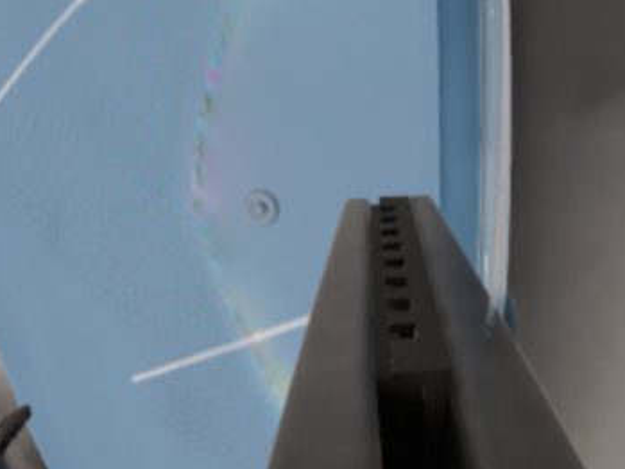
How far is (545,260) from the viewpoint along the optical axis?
117mm

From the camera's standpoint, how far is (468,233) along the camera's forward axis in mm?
121

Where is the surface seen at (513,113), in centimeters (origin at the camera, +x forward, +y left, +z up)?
(11.0, -4.8, 3.0)

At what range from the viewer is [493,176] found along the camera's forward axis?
0.112m

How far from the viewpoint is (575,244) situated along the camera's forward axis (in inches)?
4.43

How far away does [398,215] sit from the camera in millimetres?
59

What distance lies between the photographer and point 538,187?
11.2 centimetres

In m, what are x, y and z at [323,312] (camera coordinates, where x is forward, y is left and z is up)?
(0.040, -0.001, -0.006)

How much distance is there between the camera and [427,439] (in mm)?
31

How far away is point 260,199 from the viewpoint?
137 mm

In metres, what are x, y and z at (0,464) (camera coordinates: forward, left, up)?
(0.281, 0.230, -0.157)

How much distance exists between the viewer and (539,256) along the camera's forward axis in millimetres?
117
